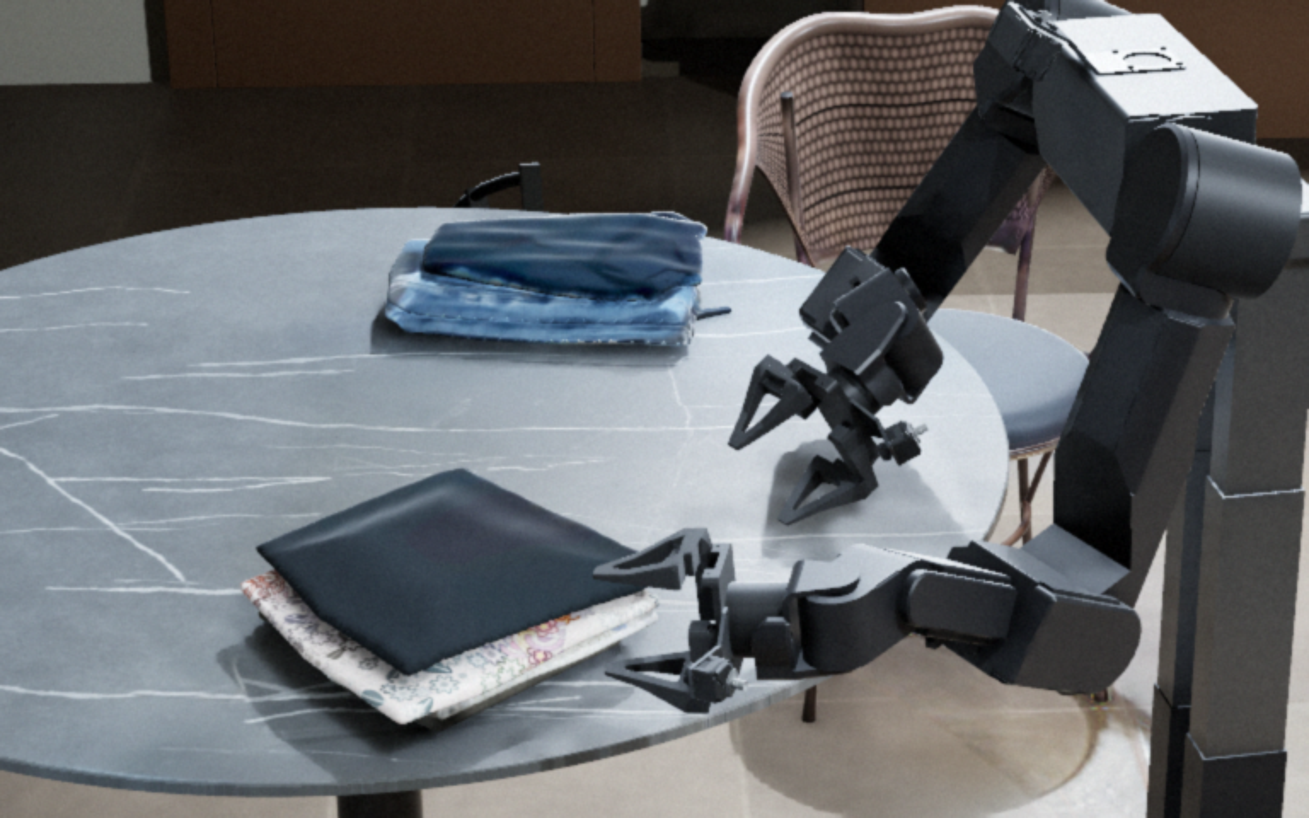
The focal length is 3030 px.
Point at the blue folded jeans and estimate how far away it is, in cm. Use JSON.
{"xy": [580, 324], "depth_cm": 319.2}
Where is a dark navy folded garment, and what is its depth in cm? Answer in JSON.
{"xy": [568, 266], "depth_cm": 321.4}
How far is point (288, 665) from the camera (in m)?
2.593
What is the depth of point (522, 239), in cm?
328.8
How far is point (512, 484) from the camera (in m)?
2.906
